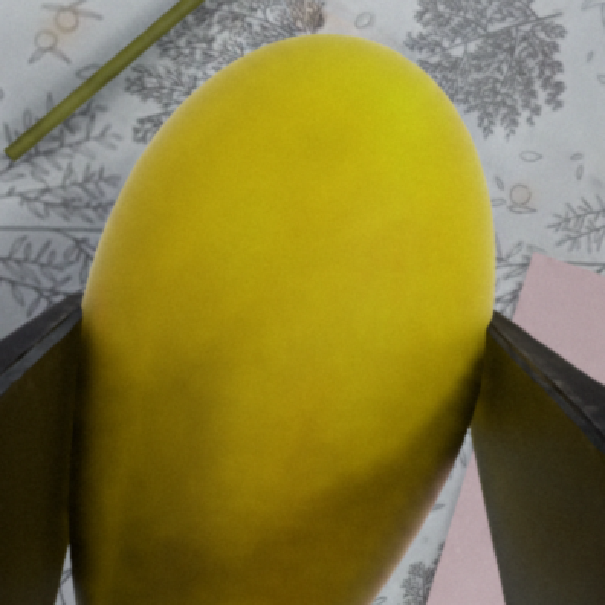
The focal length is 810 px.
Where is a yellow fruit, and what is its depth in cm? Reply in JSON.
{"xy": [286, 397], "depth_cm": 11.0}
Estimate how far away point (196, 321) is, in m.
0.113
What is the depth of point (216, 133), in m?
0.123
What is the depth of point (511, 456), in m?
0.120
